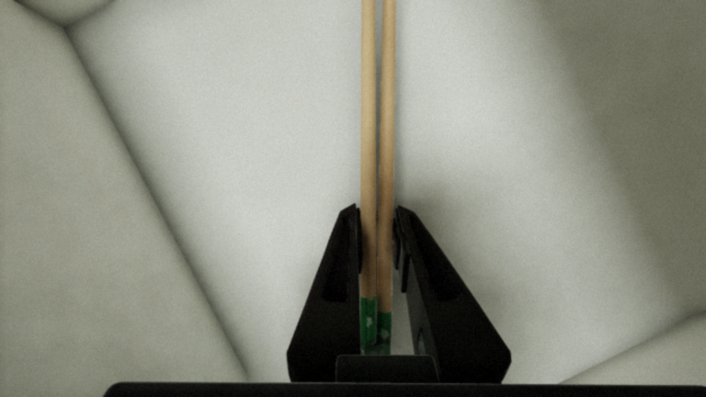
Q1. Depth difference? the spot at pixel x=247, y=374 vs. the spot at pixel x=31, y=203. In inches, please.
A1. 2.3

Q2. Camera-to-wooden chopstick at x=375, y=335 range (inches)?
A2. 4.6

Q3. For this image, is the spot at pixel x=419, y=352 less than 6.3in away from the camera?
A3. Yes

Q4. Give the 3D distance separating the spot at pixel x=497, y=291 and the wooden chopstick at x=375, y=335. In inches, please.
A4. 3.0

